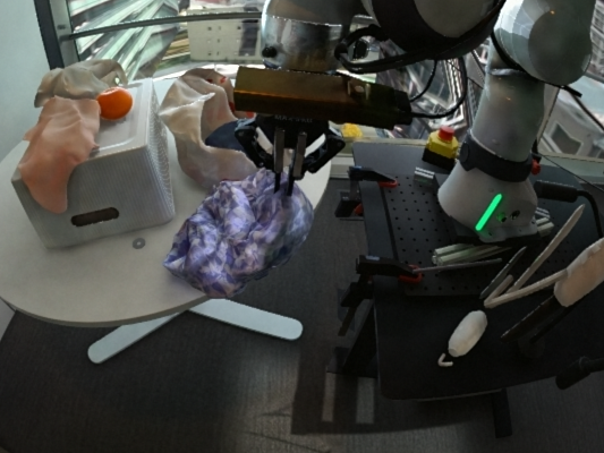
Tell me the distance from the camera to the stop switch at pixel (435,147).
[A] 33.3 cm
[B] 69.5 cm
[B] 69.5 cm
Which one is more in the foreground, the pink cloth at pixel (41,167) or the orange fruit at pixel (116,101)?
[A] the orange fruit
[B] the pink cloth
[B] the pink cloth
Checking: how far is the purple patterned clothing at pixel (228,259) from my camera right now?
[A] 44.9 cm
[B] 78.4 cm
[A] 44.9 cm
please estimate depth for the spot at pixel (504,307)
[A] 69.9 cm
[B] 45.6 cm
[B] 45.6 cm
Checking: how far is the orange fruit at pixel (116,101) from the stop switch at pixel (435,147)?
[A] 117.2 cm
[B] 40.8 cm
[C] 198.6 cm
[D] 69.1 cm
[D] 69.1 cm
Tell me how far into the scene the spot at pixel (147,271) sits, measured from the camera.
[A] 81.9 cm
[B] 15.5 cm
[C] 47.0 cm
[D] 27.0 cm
[C] 47.0 cm
